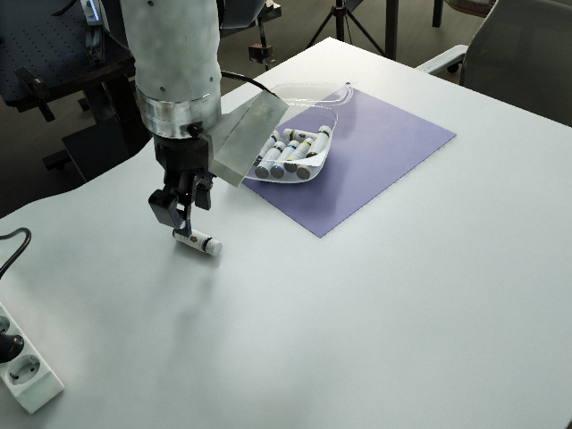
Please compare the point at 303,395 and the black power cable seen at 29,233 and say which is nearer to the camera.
the point at 303,395
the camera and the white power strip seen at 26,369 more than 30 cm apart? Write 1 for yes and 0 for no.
1
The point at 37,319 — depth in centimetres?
71.3 cm
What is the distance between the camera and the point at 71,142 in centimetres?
206.3 cm
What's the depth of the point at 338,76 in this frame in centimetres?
108.2 cm
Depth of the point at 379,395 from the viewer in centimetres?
58.7 cm
